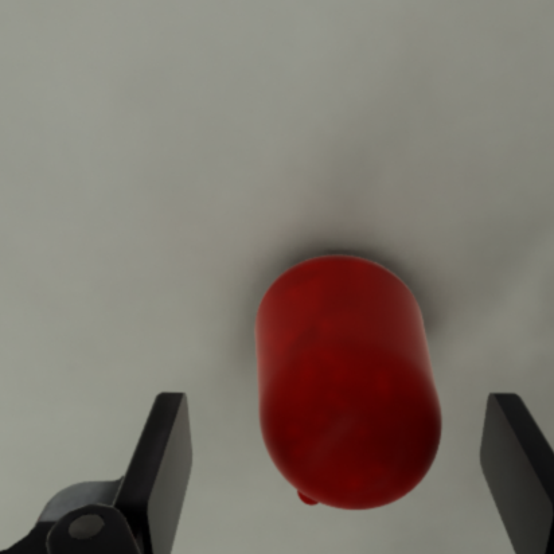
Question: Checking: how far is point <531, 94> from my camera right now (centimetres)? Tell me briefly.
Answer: Maybe 13.9cm.

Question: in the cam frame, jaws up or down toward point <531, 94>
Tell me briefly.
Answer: Needs to go up.

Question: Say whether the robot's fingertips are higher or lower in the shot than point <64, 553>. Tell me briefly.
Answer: The robot's fingertips are higher in the shot.

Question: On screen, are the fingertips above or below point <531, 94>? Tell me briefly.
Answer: The fingertips appear below point <531, 94> in the photo.

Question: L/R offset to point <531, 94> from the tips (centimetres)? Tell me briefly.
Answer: Approximately 4.6cm right.

